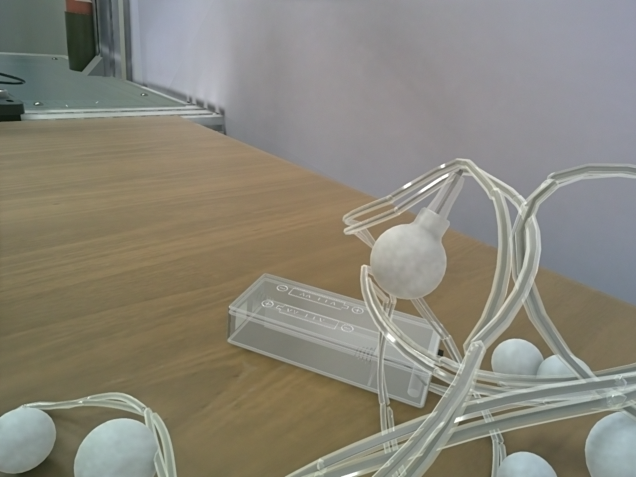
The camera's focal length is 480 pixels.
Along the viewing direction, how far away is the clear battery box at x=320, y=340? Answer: About 0.168m.
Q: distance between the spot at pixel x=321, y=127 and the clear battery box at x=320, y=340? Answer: About 0.349m.
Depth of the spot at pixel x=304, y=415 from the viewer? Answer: About 0.156m.
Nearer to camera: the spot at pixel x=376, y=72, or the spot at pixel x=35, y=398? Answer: The spot at pixel x=35, y=398.
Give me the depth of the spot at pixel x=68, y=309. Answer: About 0.194m.
